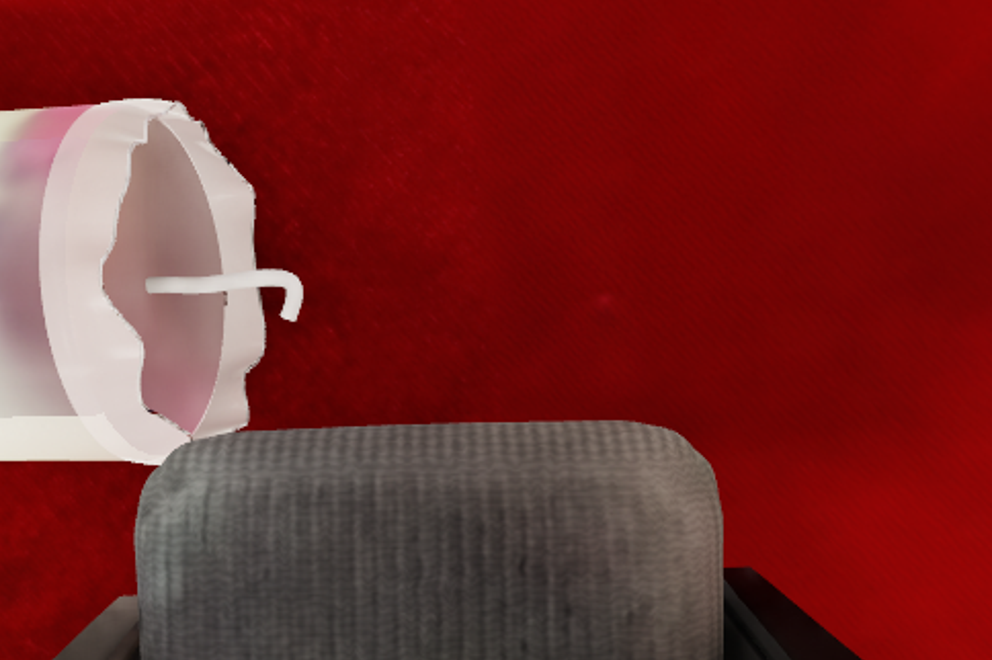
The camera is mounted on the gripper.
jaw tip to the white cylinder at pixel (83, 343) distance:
0.06 meters
